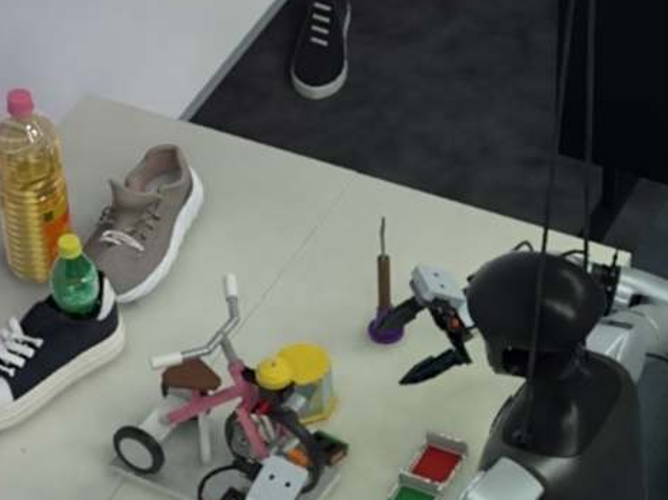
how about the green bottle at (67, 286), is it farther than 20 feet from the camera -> no
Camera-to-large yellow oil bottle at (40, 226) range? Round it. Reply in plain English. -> The large yellow oil bottle at (40, 226) lies at roughly 12 feet from the camera.
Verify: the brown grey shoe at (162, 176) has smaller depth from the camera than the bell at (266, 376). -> no
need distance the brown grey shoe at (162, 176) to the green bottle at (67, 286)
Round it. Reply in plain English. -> Going straight from the brown grey shoe at (162, 176) to the green bottle at (67, 286) covers 1 foot.
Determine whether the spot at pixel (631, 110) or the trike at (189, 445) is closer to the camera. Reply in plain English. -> Of the spot at pixel (631, 110) and the trike at (189, 445), the camera is closer to the trike at (189, 445).
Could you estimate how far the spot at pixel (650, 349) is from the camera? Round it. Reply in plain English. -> Seen from the camera, the spot at pixel (650, 349) lies at a depth of 11 feet.
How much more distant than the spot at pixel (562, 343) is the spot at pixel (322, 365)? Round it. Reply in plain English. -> Along the viewing axis, the spot at pixel (322, 365) lies beyond the spot at pixel (562, 343) by 2 feet.
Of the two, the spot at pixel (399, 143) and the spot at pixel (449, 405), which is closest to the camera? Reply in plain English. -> Between the spot at pixel (399, 143) and the spot at pixel (449, 405), the one more in the foreground is the spot at pixel (449, 405).
